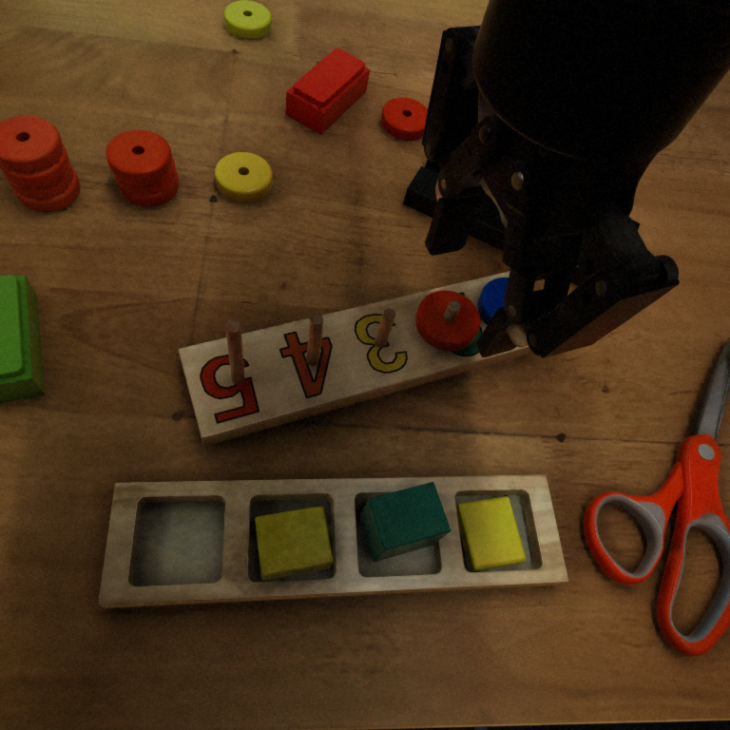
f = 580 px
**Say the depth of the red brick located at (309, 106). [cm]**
~40.3 cm

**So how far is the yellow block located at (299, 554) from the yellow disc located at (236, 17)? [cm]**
~40.8 cm

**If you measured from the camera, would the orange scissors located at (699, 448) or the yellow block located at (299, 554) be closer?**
the yellow block

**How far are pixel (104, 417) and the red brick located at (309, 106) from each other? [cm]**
~25.1 cm

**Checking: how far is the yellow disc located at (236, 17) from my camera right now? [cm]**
~45.0 cm

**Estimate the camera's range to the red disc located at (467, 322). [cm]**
~33.1 cm

